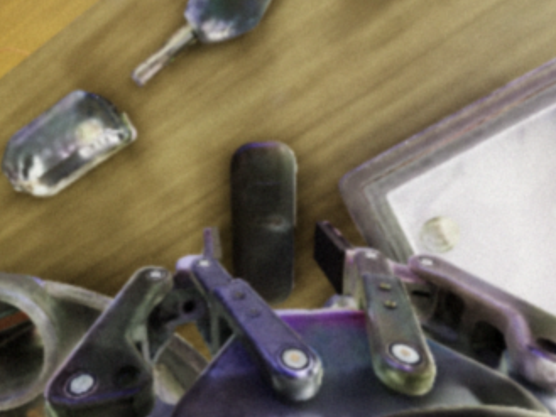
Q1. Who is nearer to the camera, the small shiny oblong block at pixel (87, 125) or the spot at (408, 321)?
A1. The spot at (408, 321).

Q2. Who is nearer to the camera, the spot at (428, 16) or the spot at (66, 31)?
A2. The spot at (66, 31).

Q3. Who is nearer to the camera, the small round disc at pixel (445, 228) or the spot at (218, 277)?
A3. The spot at (218, 277).

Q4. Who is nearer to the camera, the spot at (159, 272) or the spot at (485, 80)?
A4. The spot at (159, 272).

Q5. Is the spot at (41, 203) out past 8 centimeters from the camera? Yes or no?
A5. Yes.

